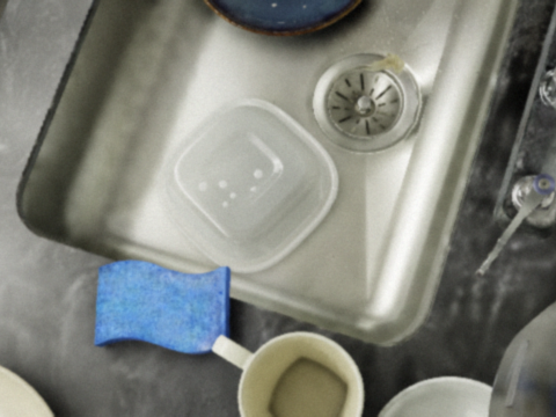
the clear plastic container at 228,196 distance to camera - 34.3 inches
lens-to-faucet handle at 535,195 distance - 27.0 inches
distance from the metal sink strainer at 370,114 to the blue sponge at 140,293 - 14.4 inches
